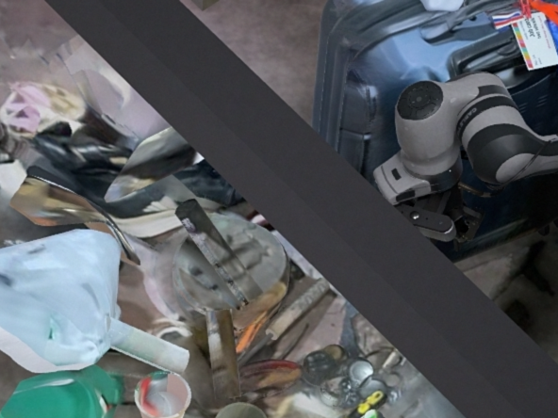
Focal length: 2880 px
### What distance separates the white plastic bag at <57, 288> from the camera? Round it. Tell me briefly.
In this image, the depth of the white plastic bag at <57, 288> is roughly 15 ft.

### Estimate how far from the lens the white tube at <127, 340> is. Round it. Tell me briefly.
In this image, the depth of the white tube at <127, 340> is roughly 15 ft.

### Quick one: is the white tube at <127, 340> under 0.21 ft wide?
yes

